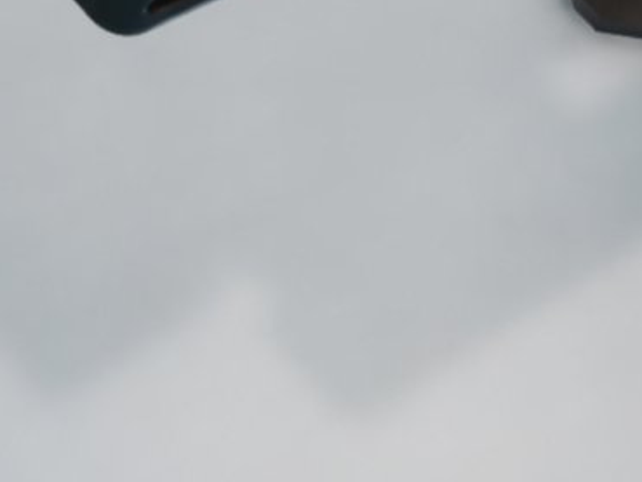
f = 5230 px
[INFO] camera-to-point at (296, 56) distance: 78.2 centimetres
[INFO] the point at (590, 232) distance from lens: 76.7 centimetres
[INFO] viewer distance to the point at (225, 381): 75.6 centimetres
[INFO] real distance the point at (4, 394) to the point at (296, 56): 7.0 centimetres
[INFO] viewer distance to the point at (4, 394): 75.5 centimetres
